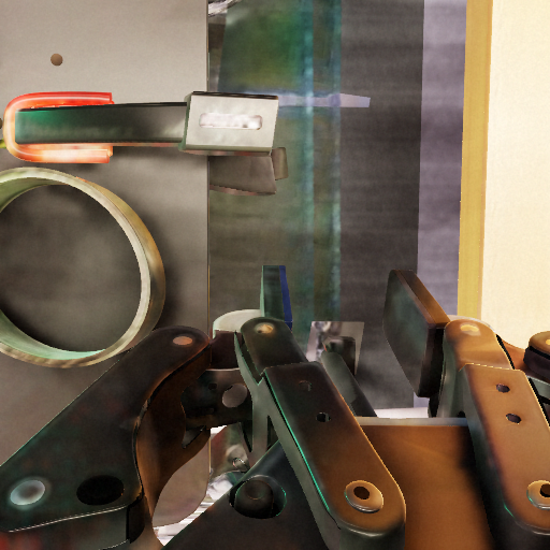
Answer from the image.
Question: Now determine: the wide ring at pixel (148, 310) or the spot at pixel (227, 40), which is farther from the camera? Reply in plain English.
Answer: Ranking the wide ring at pixel (148, 310) and the spot at pixel (227, 40) by depth, the farther comes out as the spot at pixel (227, 40).

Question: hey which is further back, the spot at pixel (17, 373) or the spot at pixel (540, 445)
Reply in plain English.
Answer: Comparing the spot at pixel (540, 445) and the spot at pixel (17, 373), the more distant object is the spot at pixel (17, 373).

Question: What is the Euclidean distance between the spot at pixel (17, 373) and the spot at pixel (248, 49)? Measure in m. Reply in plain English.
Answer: The spot at pixel (17, 373) and the spot at pixel (248, 49) sit about 0.921 m from each other.

